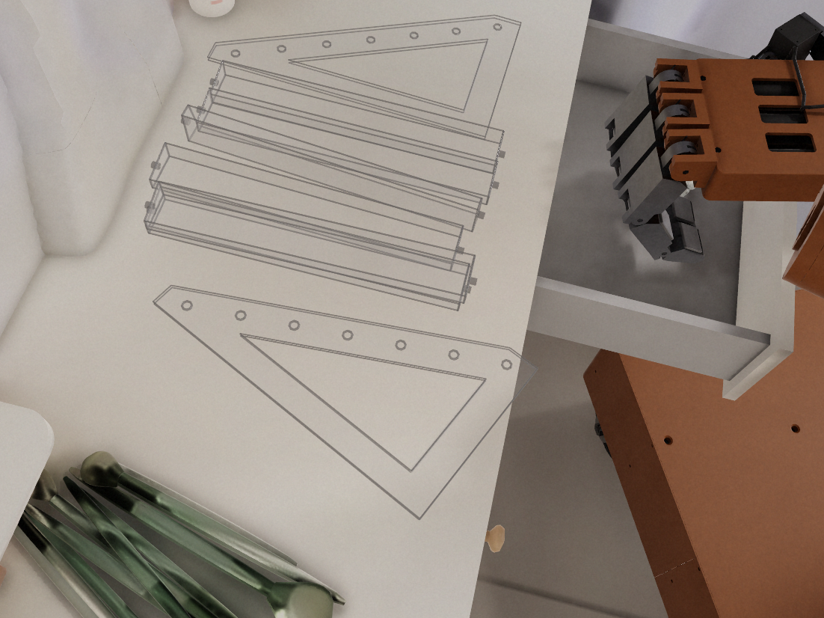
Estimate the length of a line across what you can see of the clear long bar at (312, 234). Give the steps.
Actual size ≈ 3.9 cm
Opposite edges: (305, 267), (316, 217)
Size in the image = √((316 - 305)² + (267 - 217)²) = 51 px
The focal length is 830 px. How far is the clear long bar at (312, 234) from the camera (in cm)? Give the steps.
Distance from the camera = focal length · actual size / size in the image = 830 · 3.9 / 51 = 63.5 cm
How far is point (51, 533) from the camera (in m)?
0.535
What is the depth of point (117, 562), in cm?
52.5
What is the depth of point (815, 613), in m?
0.985
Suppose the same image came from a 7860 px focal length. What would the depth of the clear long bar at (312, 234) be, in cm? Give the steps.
Distance from the camera = focal length · actual size / size in the image = 7860 · 3.9 / 51 = 601.1 cm
